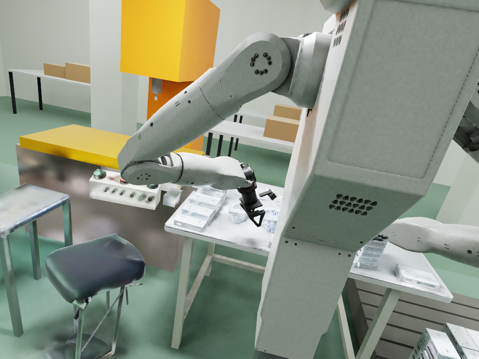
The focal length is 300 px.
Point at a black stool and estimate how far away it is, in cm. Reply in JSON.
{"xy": [95, 260], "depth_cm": 138.2}
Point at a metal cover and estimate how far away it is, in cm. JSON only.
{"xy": [426, 278], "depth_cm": 121.4}
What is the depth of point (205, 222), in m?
1.36
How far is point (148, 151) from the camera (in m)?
0.75
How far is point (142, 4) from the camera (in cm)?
161.8
